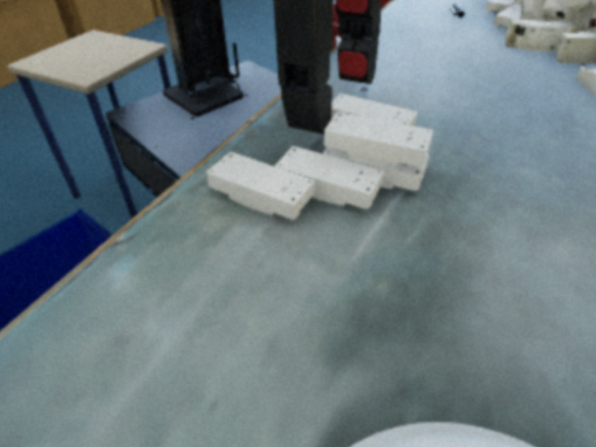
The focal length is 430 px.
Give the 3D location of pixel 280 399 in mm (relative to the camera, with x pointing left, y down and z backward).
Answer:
(10, 102, -262)

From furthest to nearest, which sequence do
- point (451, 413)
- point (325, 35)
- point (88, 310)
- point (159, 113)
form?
1. point (159, 113)
2. point (325, 35)
3. point (88, 310)
4. point (451, 413)

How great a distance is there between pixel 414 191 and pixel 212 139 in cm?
79.0

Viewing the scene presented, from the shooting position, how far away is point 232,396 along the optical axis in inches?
10.38

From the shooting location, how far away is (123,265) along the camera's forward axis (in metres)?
0.337

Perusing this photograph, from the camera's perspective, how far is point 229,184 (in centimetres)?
37.4

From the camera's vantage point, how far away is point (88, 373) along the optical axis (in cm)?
27.6

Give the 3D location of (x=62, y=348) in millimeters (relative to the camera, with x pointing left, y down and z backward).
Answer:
(153, 80, -289)

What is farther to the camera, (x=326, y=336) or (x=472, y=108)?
(x=472, y=108)

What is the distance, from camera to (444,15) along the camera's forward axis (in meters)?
0.737

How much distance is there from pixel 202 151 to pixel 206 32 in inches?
13.88

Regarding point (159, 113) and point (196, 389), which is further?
point (159, 113)

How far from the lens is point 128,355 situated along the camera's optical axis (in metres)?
0.284

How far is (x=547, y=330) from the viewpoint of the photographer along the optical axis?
0.950 feet

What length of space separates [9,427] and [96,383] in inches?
1.87

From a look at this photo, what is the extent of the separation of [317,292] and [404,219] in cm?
10.7

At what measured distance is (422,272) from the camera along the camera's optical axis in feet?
1.070
